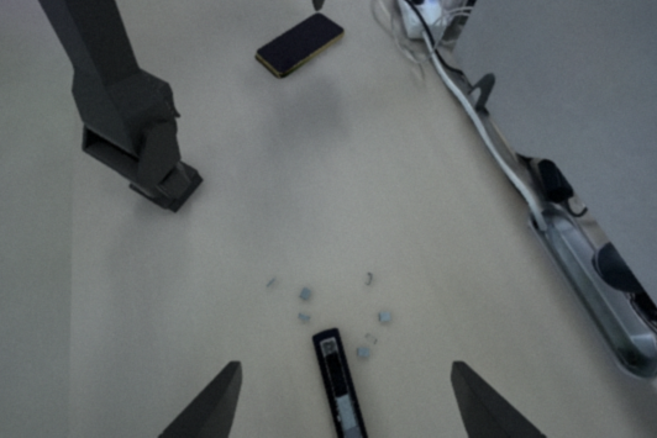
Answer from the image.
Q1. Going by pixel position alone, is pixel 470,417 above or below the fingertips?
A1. below

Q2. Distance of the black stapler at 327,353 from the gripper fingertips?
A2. 0.22 meters

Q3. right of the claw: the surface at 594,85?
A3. yep

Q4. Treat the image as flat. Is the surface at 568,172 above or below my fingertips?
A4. above

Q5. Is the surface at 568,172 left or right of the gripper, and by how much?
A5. 0.29 meters right

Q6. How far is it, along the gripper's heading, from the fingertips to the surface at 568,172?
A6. 0.26 meters

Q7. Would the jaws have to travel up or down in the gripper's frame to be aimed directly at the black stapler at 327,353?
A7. down

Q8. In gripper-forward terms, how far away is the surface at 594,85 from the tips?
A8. 0.23 meters

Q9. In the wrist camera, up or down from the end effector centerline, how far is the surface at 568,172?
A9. 0.03 meters up

